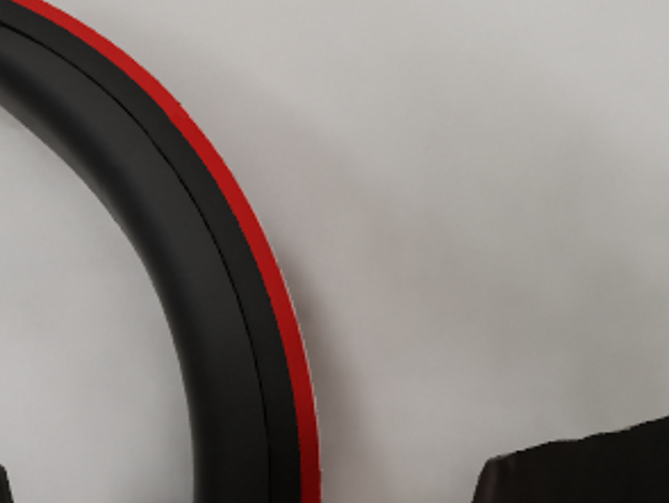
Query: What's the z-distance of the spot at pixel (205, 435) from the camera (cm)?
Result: 8.4cm
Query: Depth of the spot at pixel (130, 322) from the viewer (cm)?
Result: 12.4cm
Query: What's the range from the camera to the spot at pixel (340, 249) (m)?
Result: 0.128m
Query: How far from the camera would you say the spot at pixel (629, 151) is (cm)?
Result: 13.4cm
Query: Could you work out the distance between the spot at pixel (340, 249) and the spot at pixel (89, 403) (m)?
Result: 0.055m
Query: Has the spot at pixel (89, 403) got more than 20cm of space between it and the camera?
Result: nope
